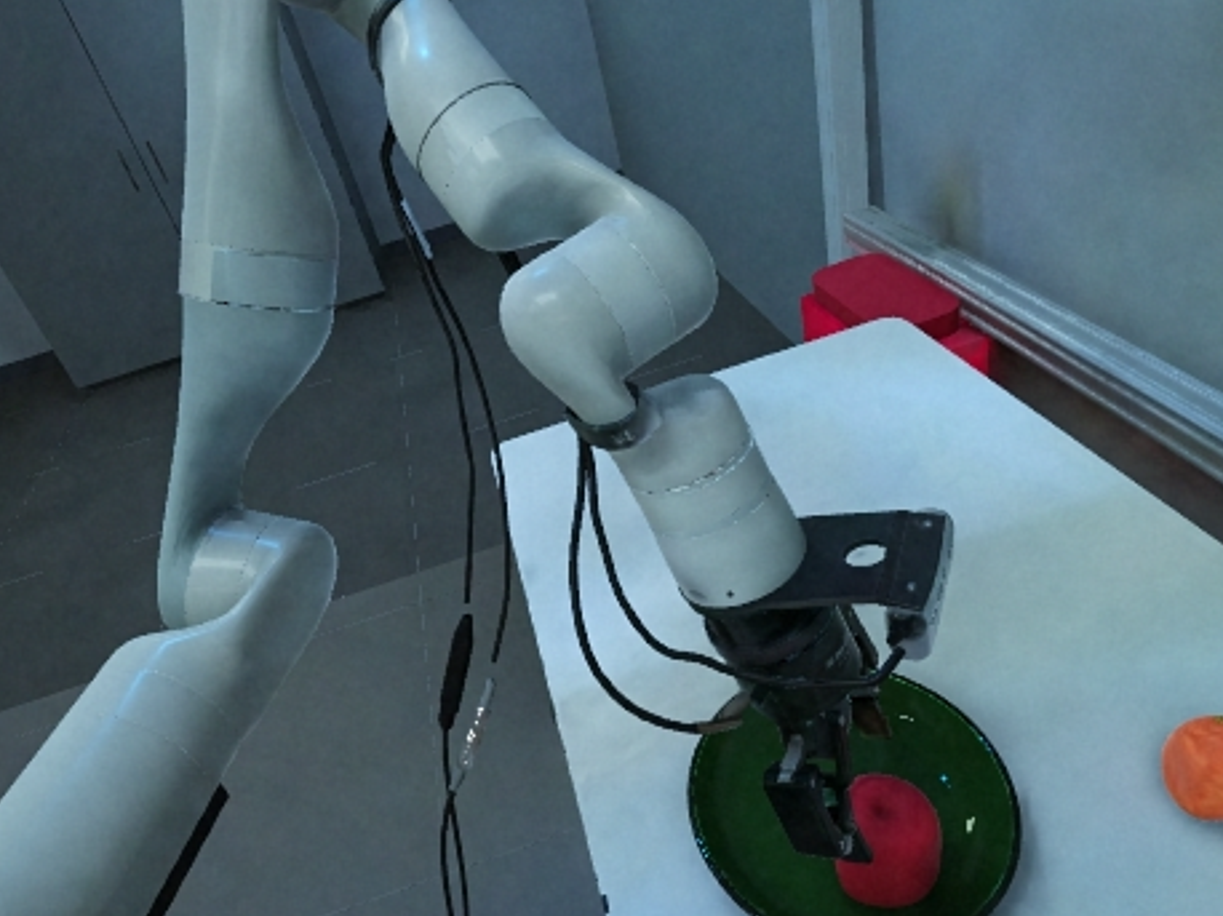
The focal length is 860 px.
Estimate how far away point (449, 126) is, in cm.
42.4
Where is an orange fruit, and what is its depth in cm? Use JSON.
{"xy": [1197, 767], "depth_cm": 55.3}
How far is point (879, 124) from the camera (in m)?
1.48
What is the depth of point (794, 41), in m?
1.70
